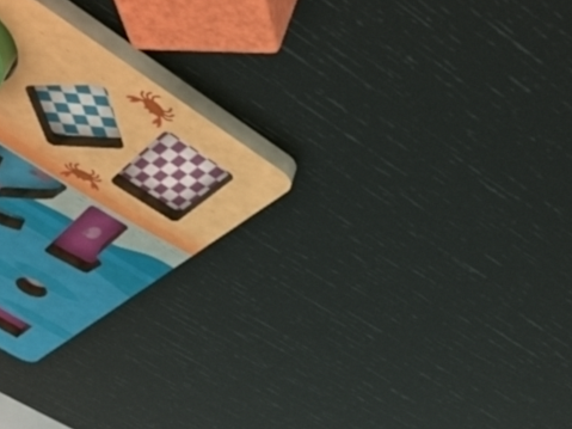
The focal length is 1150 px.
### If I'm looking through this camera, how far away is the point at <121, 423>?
The point at <121, 423> sits about 19.4 inches away.

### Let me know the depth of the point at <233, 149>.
Close to 12.7 inches.

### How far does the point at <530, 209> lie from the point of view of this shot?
12.6 inches or so.

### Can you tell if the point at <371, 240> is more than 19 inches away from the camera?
No

